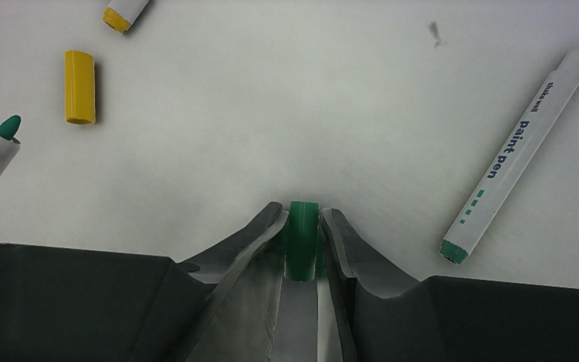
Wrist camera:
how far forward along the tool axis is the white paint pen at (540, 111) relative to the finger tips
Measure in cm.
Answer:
4.4
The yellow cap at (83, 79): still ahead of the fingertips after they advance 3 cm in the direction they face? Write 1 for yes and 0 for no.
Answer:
1
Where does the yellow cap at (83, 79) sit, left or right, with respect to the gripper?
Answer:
left
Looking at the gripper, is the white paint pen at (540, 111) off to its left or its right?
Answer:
right
